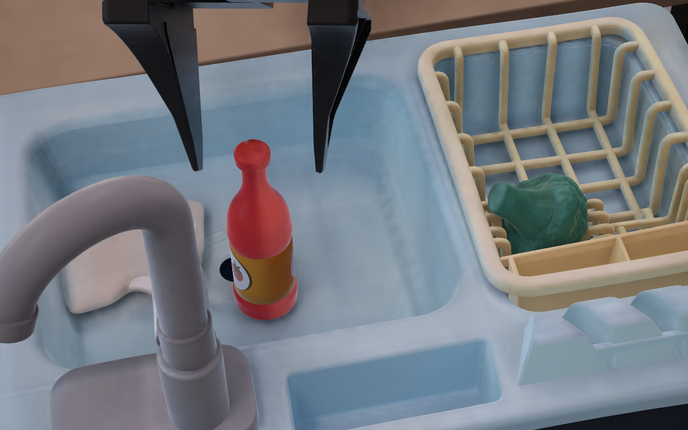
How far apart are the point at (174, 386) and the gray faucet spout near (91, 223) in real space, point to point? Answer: 116 mm or so.
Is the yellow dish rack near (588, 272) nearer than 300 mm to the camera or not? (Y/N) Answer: N
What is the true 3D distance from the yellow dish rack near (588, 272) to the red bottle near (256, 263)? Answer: 161 mm
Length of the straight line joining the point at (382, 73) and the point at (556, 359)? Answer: Close to 218 mm.
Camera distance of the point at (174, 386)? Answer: Close to 546 mm.
